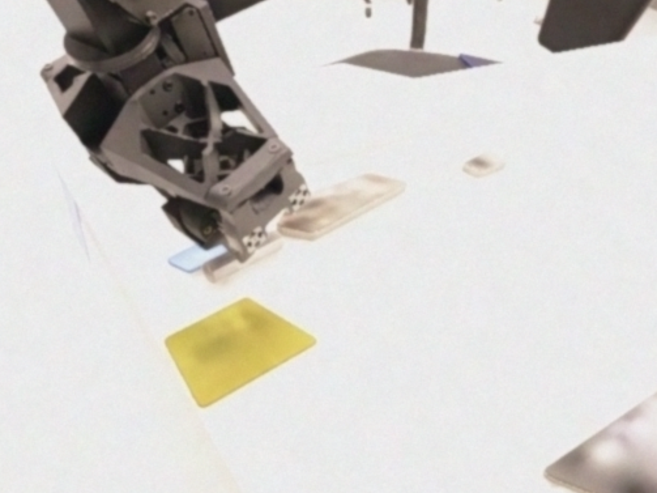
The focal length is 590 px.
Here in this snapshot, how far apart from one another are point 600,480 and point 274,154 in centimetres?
24.0

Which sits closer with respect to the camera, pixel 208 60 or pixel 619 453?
pixel 208 60

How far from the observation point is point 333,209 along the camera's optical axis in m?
0.455

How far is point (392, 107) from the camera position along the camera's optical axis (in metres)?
0.565

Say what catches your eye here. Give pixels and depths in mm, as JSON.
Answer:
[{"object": "beige slab", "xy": [336, 196], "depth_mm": 469}]

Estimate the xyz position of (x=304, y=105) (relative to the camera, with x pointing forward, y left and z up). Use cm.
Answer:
(55.0, 2.0, 13.0)

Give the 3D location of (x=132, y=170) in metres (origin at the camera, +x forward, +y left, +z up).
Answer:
(0.269, 0.084, 0.033)

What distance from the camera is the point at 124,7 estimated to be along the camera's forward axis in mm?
228

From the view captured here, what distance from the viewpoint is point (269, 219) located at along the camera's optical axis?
27.5 cm

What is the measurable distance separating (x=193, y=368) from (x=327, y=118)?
0.914 ft

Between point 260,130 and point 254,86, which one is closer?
point 260,130

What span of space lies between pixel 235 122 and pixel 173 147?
11.33 inches

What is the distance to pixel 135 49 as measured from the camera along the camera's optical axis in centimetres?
24.8

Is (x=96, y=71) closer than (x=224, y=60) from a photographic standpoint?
Yes

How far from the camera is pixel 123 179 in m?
0.332

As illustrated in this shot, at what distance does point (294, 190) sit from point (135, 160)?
0.225 ft

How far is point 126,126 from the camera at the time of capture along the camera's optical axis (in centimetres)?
26.3

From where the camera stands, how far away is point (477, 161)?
0.532 m
